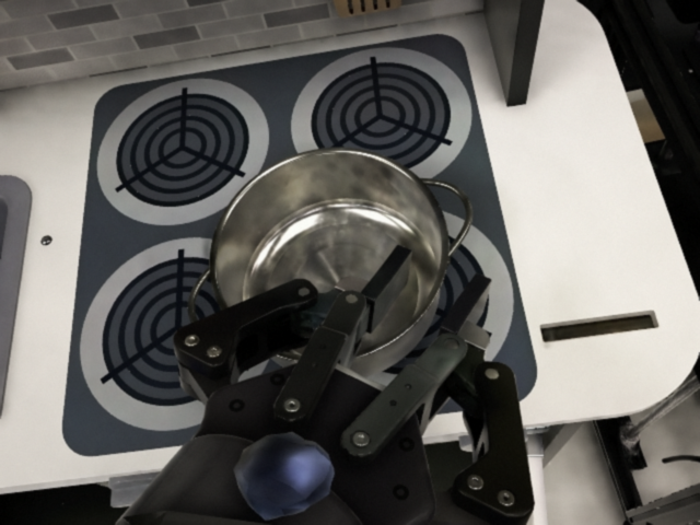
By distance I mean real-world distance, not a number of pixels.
**I'd like to know the distance between the point at (x=528, y=89) and the point at (x=178, y=136). Don't use digits.**
Two hundred thirty millimetres

**Please report the distance between the lens and the point at (x=528, y=89). Don't use digits.**
Four hundred ten millimetres

**Figure out whether the point at (x=452, y=471) or the point at (x=178, y=136) is nearer the camera.**
The point at (x=178, y=136)

**For the point at (x=278, y=465) and the point at (x=74, y=275), whose distance to the camera is larger?**
The point at (x=74, y=275)

**For my depth test, please say which of the point at (x=271, y=362) and the point at (x=218, y=38) is the farther object.**
The point at (x=218, y=38)

